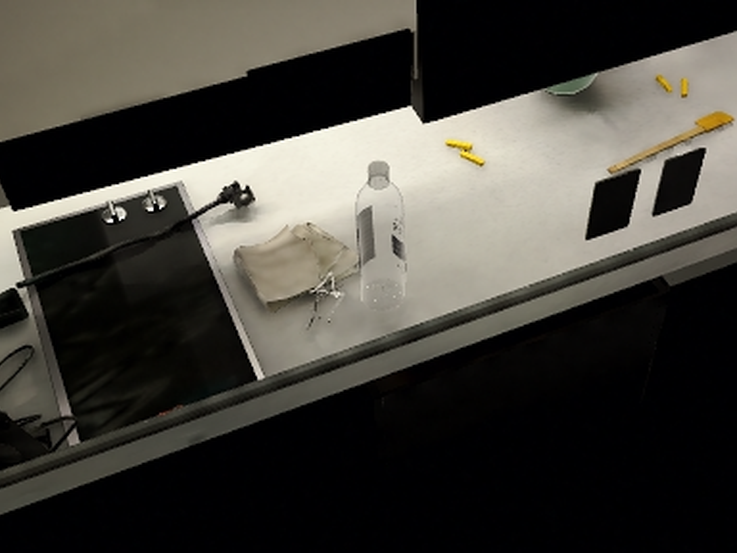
The spatula at pixel (711,123) sits 191 cm from the camera.
From where the picture was taken, the beige folded cloth at pixel (286,267) is about 170 cm away.
In this image, the depth of the clear water bottle at pixel (382,287) is roughly 160 cm.
